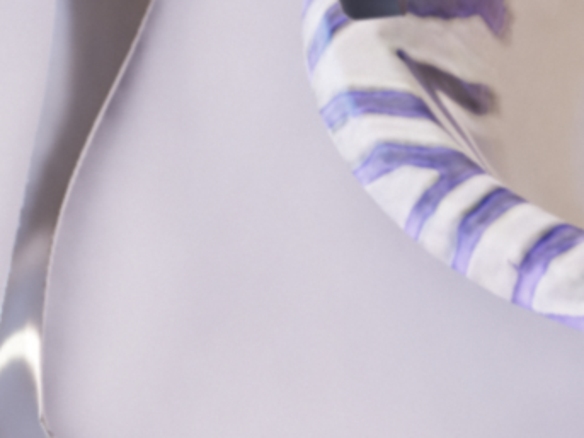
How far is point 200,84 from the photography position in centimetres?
79.5

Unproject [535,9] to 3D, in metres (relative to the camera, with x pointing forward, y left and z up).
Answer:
(0.776, -0.034, 0.029)

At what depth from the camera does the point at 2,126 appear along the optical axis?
797mm

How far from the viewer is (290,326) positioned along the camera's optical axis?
29.85 inches

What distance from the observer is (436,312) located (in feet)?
2.475

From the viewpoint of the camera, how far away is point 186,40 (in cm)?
80.2

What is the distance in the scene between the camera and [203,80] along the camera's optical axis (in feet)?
2.609

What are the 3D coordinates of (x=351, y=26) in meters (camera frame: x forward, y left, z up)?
(0.737, -0.008, 0.025)

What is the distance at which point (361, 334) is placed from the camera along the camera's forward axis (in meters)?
0.754

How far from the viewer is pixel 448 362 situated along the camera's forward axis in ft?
2.452

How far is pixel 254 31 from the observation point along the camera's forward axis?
2.626 ft
